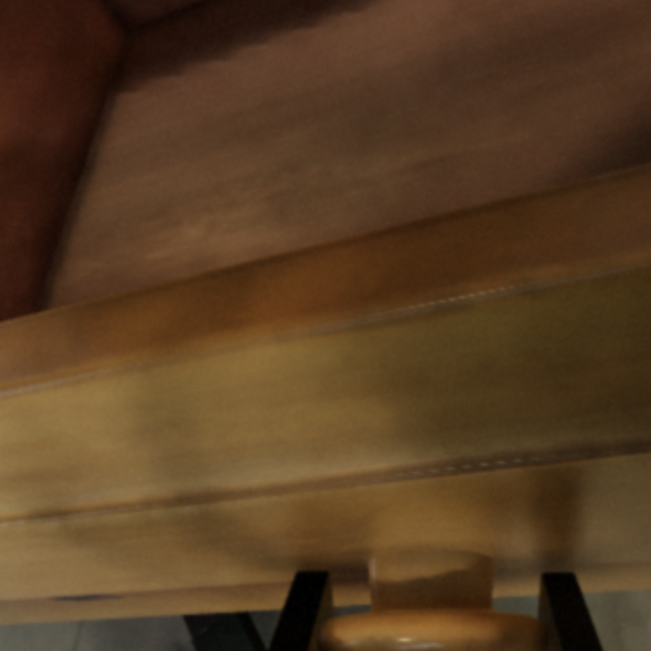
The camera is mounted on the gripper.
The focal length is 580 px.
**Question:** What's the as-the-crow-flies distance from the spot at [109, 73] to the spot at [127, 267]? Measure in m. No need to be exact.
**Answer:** My estimate is 0.18 m.

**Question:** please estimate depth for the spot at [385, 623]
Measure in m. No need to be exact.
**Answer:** It's roughly 0.09 m from the lens.

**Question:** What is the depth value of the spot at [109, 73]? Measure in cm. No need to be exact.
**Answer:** It's 45 cm away.

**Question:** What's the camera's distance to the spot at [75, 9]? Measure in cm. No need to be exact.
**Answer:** That's 43 cm.

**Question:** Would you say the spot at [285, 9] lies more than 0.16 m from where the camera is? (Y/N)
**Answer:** Y.

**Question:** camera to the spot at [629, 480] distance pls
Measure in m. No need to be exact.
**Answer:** Roughly 0.07 m.

